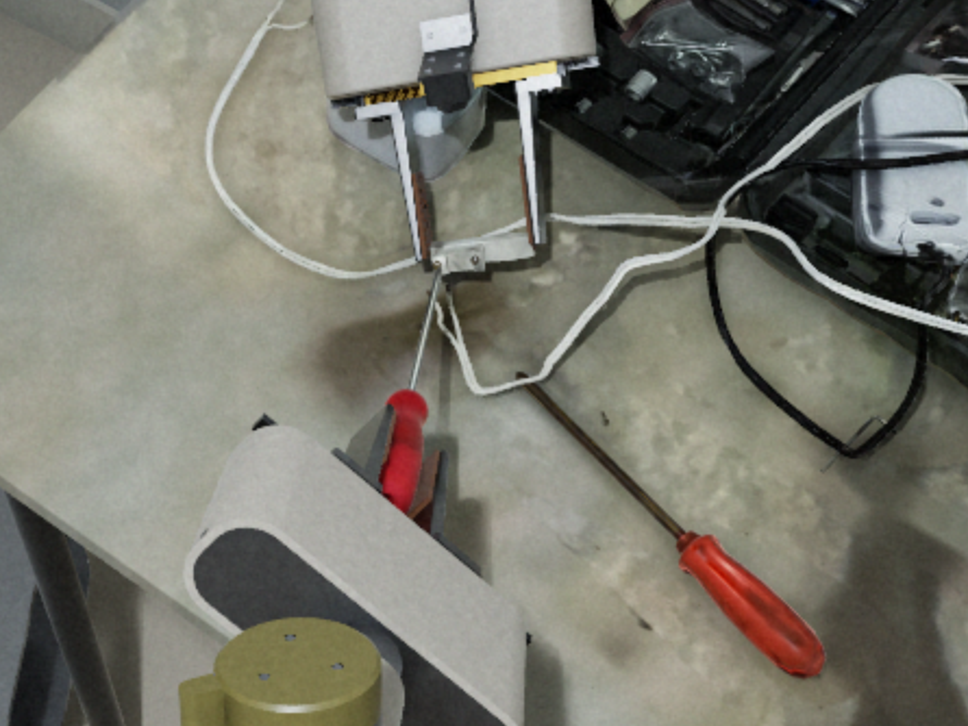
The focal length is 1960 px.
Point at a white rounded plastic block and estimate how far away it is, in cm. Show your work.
Position in the image: (938, 227)
Edge pixels: (916, 167), (925, 262)
Apparent size = sqrt((925 - 916)^2 + (262 - 167)^2) = 95 px
Actual size: about 5.5 cm
Distance from the camera = focal length * actual size / apparent size = 1960 * 5.5 / 95 = 113.5 cm
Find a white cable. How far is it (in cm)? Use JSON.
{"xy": [714, 224], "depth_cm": 107.6}
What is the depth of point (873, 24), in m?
1.15
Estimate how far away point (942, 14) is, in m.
1.18
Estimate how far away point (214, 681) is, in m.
0.59
